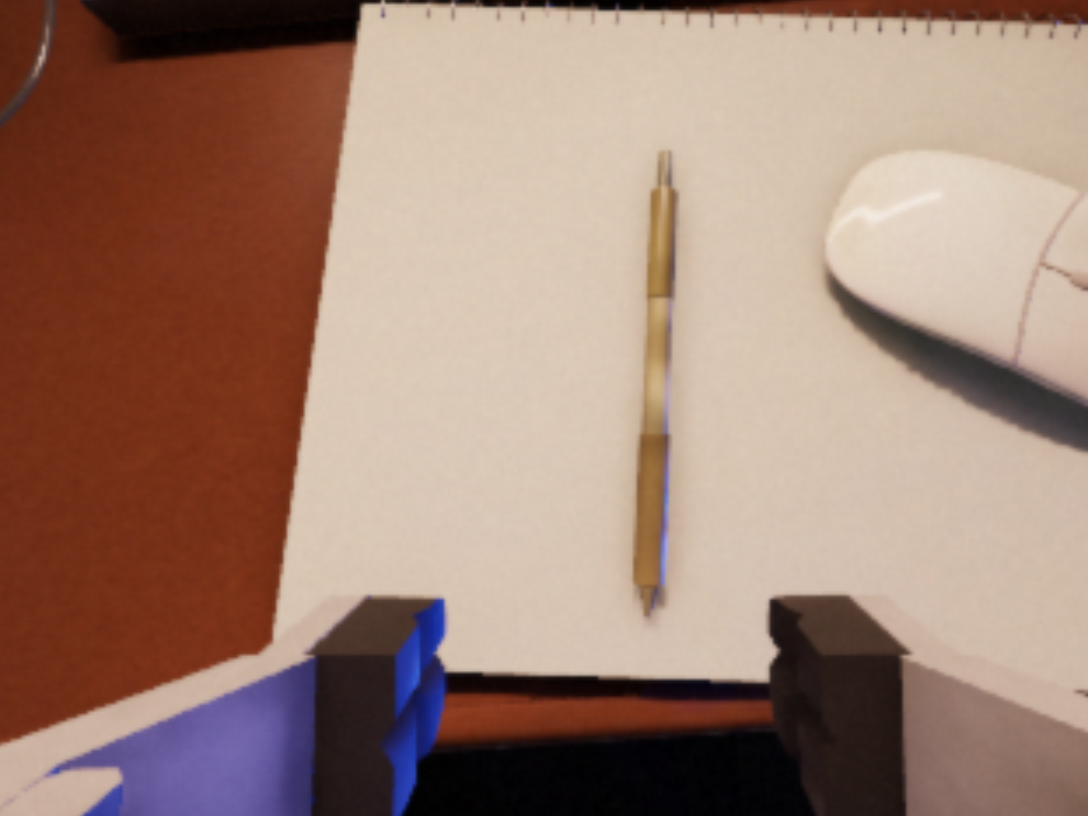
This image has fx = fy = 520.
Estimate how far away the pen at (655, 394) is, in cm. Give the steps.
True size ≈ 14.0 cm
Opposite edges: (647, 615), (665, 151)
Size in pixels = √((665 - 647)² + (615 - 151)²) = 464 px
Depth = focal length · true size / size in pixels = 520 · 14.0 / 464 = 15.7 cm
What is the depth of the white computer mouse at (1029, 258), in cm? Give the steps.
True size ≈ 5.7 cm
Opposite edges: (986, 356), (1062, 185)
Size in pixels = √((1062 - 986)² + (356 - 185)²) = 187 px
Depth = focal length · true size / size in pixels = 520 · 5.7 / 187 = 15.9 cm
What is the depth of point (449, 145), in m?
0.18
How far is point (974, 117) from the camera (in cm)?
18.0
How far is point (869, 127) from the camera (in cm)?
18.0
